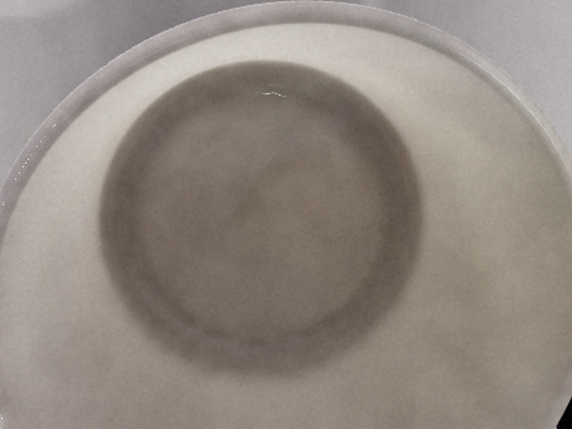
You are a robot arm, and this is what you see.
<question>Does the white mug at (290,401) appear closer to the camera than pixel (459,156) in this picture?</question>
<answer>no</answer>
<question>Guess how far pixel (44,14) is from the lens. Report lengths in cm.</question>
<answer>That's 12.8 centimeters.</answer>
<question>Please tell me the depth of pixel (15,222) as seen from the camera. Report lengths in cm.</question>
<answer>5.5 centimeters from the camera.</answer>
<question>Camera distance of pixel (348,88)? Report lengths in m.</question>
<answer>Maybe 0.130 meters.</answer>
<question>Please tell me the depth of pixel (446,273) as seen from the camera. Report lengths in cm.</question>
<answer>Pixel (446,273) sits about 11.7 centimeters away.</answer>
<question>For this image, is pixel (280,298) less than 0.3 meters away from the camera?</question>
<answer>yes</answer>
